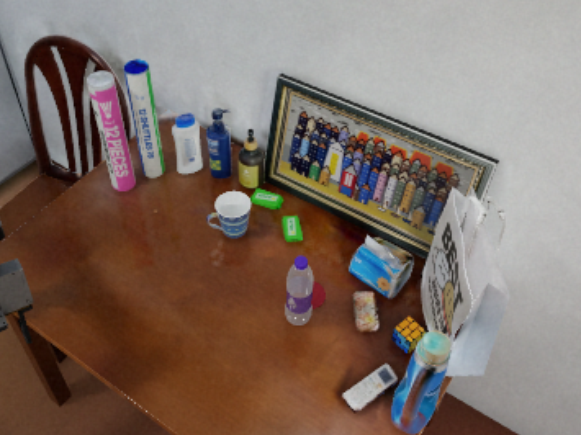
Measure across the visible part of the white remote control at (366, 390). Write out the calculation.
Actual span ≈ 13.7 cm
Edges: (346, 405), (393, 371)
Span in the image = √((393 − 346)² + (405 − 371)²) = 58 px
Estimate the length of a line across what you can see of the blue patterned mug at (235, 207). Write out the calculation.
Actual span ≈ 11.8 cm
Edges: (222, 231), (243, 193)
Span in the image = √((243 − 222)² + (231 − 193)²) = 43 px
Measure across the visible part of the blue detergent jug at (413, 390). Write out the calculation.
Actual span ≈ 9.0 cm
Edges: (397, 385), (438, 398)
Span in the image = √((438 − 397)² + (398 − 385)²) = 43 px
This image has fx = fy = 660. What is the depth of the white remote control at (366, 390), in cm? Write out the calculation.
Distance = focal length × actual span / span in the image = 660 × 13.7 / 58 = 155.9 cm
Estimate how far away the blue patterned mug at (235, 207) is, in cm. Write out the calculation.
Distance = focal length × actual span / span in the image = 660 × 11.8 / 43 = 181.1 cm
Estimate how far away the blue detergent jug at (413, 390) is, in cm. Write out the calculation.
Distance = focal length × actual span / span in the image = 660 × 9.0 / 43 = 138.1 cm
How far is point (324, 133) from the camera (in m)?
1.785
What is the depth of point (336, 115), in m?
1.740
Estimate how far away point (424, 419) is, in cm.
141.7
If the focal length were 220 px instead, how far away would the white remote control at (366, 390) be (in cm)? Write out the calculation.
Distance = focal length × actual span / span in the image = 220 × 13.7 / 58 = 52.0 cm
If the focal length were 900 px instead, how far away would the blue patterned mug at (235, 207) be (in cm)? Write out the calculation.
Distance = focal length × actual span / span in the image = 900 × 11.8 / 43 = 247.0 cm
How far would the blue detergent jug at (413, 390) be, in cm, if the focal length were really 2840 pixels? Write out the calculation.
Distance = focal length × actual span / span in the image = 2840 × 9.0 / 43 = 594.4 cm
